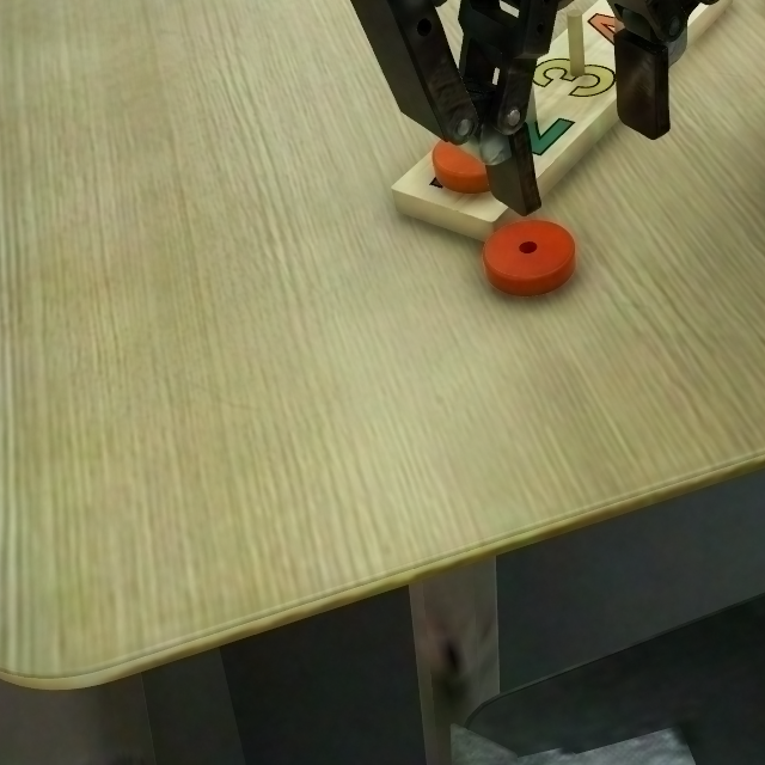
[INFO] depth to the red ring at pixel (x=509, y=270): 421 mm
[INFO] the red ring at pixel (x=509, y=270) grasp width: 36 mm
